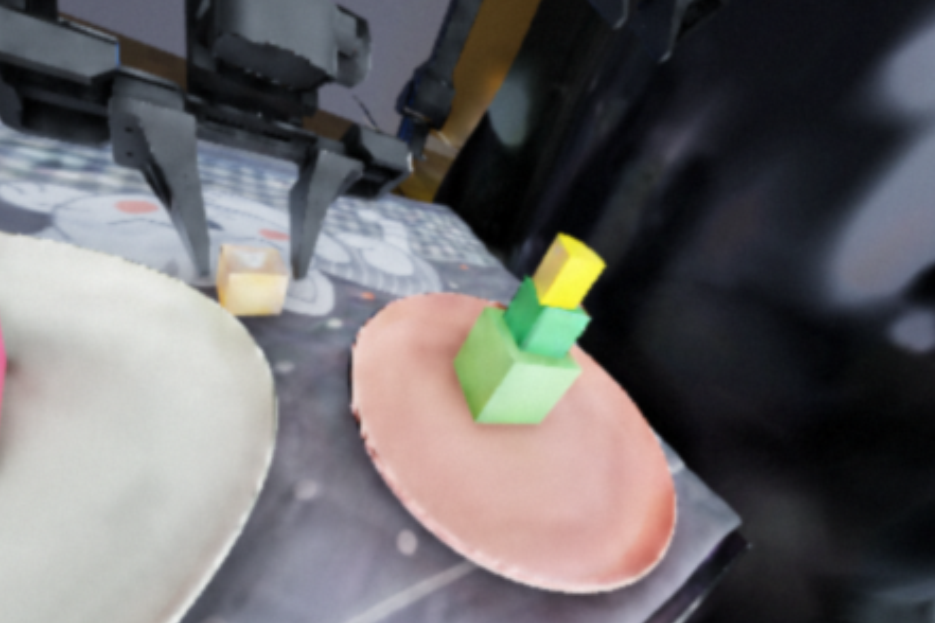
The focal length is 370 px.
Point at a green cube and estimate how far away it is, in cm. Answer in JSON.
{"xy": [495, 359], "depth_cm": 21.0}
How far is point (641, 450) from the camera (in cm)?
24.1
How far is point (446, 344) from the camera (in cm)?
26.7
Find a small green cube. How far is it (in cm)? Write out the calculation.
Position in the image: (565, 325)
Edges: (509, 305), (575, 340)
Span in the image = sqrt((575 - 509)^2 + (340 - 305)^2) = 75 px
Actual span: about 4.3 cm
Distance from the camera = focal length * actual span / span in the image = 370 * 4.3 / 75 = 21.2 cm
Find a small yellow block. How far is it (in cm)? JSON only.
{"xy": [567, 268], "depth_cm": 18.1}
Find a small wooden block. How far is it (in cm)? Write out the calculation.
Position in the image: (238, 265)
Edges: (248, 315), (254, 248)
Span in the image = sqrt((254 - 248)^2 + (315 - 248)^2) = 67 px
Actual span: about 3.9 cm
Distance from the camera = focal length * actual span / span in the image = 370 * 3.9 / 67 = 21.5 cm
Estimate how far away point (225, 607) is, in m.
0.113
